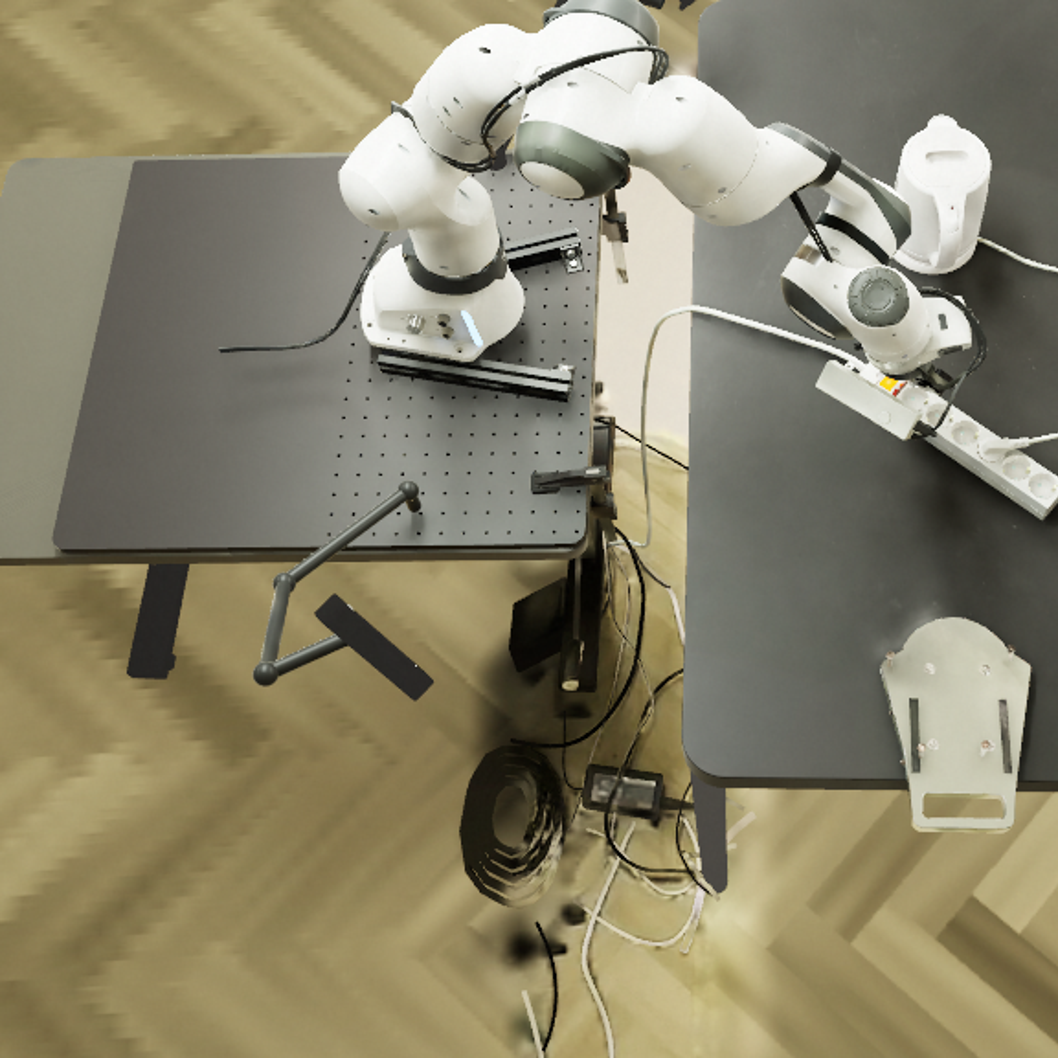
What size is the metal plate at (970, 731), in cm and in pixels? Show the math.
Actual size ~ 27.9 cm
Opposite edges: (951, 831), (956, 617)
Size in the image = sqrt((956 - 951)**2 + (831 - 617)**2) = 214 px
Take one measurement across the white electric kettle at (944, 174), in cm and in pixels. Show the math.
Actual size ~ 19.9 cm
Opposite edges: (924, 262), (956, 123)
Size in the image = sqrt((956 - 924)**2 + (262 - 123)**2) = 143 px
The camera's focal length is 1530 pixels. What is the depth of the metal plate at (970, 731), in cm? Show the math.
Depth = focal length * actual size / size in the image = 1530 * 27.9 / 214 = 199.5 cm
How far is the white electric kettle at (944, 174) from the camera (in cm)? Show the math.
Depth = focal length * actual size / size in the image = 1530 * 19.9 / 143 = 212.9 cm
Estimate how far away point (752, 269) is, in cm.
224.0
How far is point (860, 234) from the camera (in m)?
1.763
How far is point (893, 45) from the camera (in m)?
2.424
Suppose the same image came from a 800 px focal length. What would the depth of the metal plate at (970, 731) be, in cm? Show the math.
Depth = focal length * actual size / size in the image = 800 * 27.9 / 214 = 104.3 cm
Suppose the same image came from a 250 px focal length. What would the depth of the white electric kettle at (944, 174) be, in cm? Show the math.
Depth = focal length * actual size / size in the image = 250 * 19.9 / 143 = 34.8 cm
